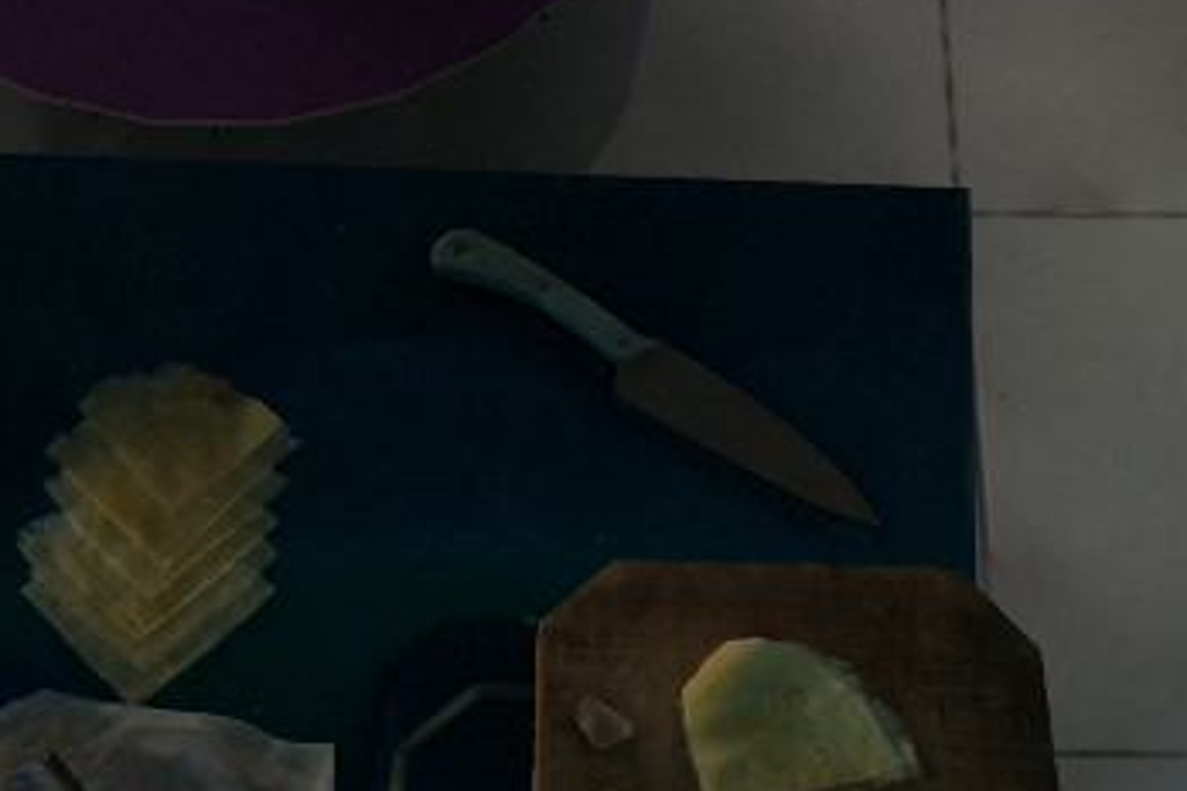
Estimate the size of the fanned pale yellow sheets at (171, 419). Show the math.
Real size ≈ 5.4 cm
Opposite edges: (123, 463), (221, 375)
Size in pixels = sqrt((221 - 123)^2 + (463 - 375)^2) = 132 px
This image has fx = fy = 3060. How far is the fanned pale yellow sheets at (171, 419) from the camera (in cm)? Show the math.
Distance = focal length * real size / size in pixels = 3060 * 5.4 / 132 = 125.2 cm
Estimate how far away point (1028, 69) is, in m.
2.155
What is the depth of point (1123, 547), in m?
2.012
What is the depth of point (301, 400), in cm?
120.5
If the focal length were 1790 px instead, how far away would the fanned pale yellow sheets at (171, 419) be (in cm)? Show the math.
Distance = focal length * real size / size in pixels = 1790 * 5.4 / 132 = 73.2 cm
